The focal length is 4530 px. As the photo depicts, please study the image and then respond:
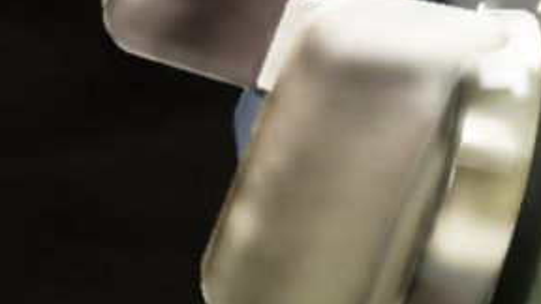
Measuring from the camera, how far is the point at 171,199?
0.799 metres

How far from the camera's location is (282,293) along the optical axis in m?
0.561

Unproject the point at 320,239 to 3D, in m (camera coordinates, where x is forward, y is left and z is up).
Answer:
(0.558, -0.006, -0.011)

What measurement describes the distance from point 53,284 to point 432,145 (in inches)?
10.44

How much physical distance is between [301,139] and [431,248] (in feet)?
0.073

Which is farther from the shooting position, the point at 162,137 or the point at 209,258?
the point at 162,137

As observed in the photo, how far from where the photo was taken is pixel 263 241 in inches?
21.95

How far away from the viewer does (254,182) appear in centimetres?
55.5

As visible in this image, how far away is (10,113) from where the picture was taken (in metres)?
0.785

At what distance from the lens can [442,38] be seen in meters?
0.547

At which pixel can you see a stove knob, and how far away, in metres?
(340, 205), 0.556 metres

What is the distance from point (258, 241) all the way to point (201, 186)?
0.789 ft

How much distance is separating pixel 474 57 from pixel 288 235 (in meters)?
0.033

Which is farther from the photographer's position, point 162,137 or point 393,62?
point 162,137

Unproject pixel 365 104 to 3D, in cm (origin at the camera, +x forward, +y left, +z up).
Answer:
(54.9, -1.1, 0.6)

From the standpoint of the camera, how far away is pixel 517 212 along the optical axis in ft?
1.777

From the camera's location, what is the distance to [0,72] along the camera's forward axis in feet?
2.559
